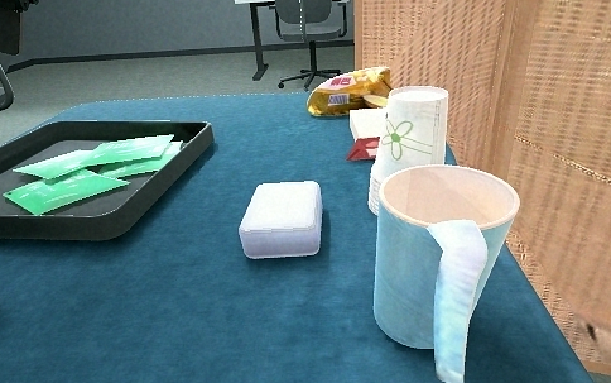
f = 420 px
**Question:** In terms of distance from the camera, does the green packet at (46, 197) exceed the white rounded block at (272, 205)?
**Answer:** Yes.

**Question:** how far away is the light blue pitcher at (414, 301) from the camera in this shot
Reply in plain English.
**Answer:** The range from the camera to the light blue pitcher at (414, 301) is 24.4 cm.

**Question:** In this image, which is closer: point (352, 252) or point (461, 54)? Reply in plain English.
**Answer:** Between point (352, 252) and point (461, 54), the one closer to the camera is point (352, 252).

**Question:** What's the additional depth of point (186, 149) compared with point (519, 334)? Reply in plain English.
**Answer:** Measured from the camera, point (186, 149) sits behind point (519, 334) by 25.3 cm.

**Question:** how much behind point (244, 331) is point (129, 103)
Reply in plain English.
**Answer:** The front-to-back separation from point (244, 331) back to point (129, 103) is 57.2 cm.

